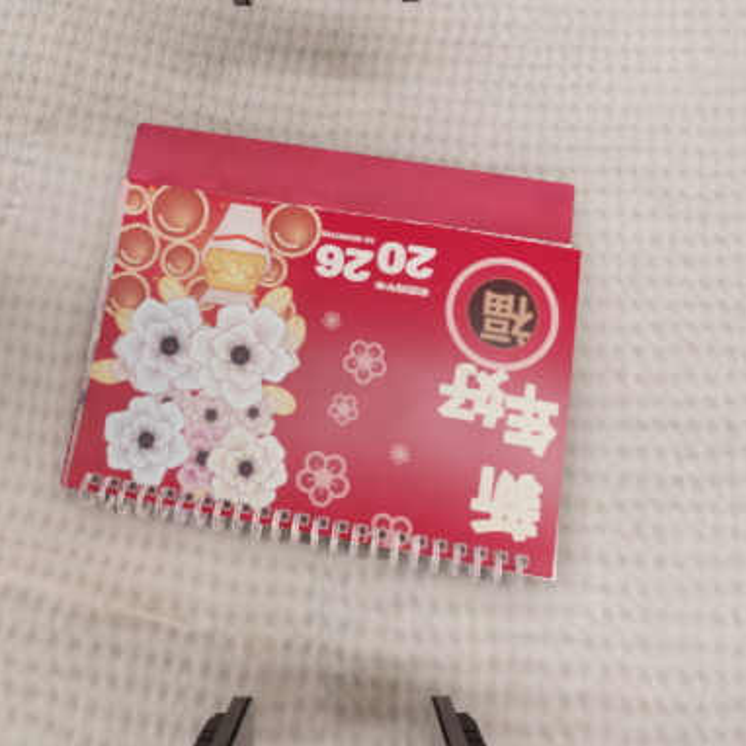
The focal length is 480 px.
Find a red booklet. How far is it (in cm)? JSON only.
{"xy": [413, 313], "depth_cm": 20.7}
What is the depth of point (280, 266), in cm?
21.3
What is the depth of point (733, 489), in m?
0.212
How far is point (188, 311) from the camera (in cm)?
21.2
